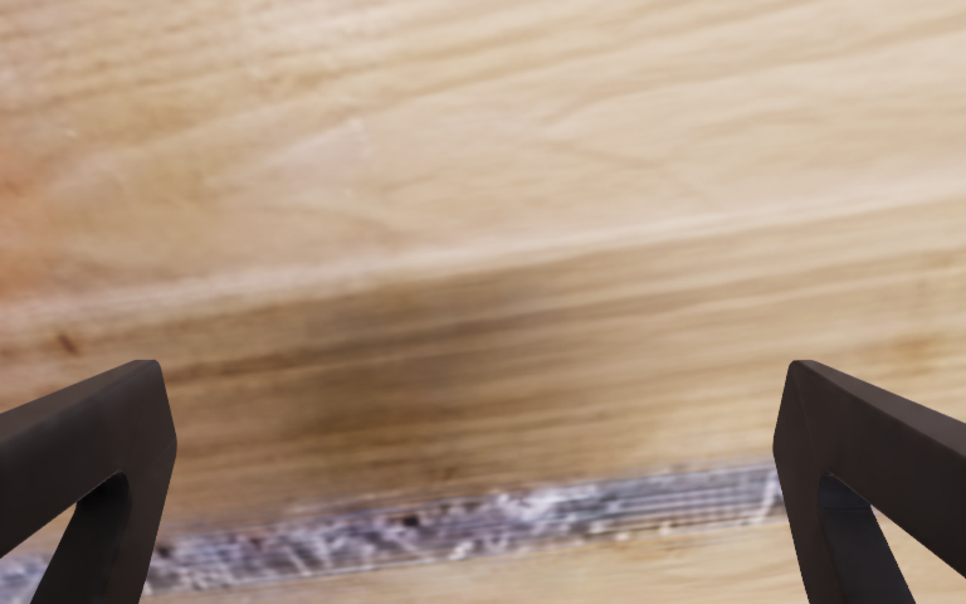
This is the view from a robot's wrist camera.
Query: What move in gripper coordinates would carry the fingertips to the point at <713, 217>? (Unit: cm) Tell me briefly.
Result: Move 4.9 cm right, 1.0 cm down and 7.8 cm forward.
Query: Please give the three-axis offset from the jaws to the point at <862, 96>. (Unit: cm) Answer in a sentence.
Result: The fingertips need to go 7.5 cm right, 1.5 cm up and 7.8 cm forward.
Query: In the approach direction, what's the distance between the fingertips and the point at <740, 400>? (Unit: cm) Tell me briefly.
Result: 7.7 cm in the pointing direction.
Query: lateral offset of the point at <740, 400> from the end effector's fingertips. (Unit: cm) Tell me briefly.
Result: For the point at <740, 400>: 6.2 cm right.
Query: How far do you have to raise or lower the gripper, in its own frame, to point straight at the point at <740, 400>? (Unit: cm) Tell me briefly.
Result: Move the gripper 5.7 cm down.
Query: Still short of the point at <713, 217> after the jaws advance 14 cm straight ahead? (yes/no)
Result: No
